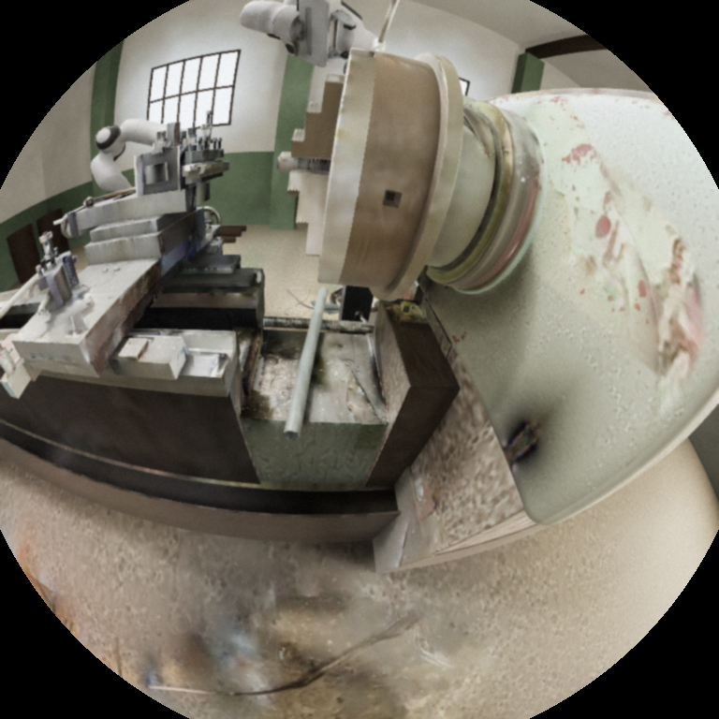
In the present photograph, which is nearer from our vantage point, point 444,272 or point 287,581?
point 444,272

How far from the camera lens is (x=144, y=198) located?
1.233 feet

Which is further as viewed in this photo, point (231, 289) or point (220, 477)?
point (220, 477)

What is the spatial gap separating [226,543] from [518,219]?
1.247 metres

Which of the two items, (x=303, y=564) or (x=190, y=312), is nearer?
(x=190, y=312)

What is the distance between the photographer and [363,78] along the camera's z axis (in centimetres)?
15.9

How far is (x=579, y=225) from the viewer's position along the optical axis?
0.193m

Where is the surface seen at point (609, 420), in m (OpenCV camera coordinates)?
(0.222, 0.054, 0.166)

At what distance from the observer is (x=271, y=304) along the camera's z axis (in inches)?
79.21

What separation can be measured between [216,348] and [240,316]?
19.8 centimetres

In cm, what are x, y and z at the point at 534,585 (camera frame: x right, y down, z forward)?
(79.4, 102.8, 75.9)

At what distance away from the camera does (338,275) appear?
1.082ft

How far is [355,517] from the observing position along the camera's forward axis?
0.639 m

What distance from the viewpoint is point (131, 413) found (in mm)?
429

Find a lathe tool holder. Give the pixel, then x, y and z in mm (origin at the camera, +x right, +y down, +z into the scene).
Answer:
(61, 273), at (-519, -149, 253)

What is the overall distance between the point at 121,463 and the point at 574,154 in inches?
47.09

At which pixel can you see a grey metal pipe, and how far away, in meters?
(316, 315), 0.701 meters

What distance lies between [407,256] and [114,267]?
57.6 centimetres

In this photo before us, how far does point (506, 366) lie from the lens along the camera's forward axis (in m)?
0.327
